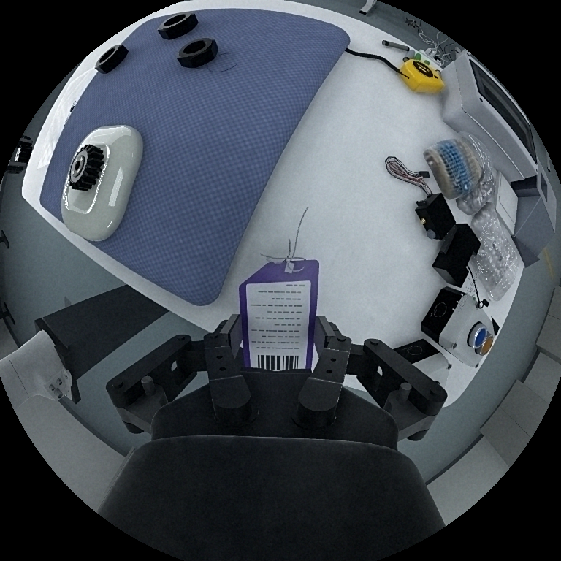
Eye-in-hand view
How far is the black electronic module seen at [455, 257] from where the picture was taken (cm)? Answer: 17.6
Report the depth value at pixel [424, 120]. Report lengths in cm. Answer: 16.8
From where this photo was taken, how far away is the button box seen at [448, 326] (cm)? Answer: 17.5
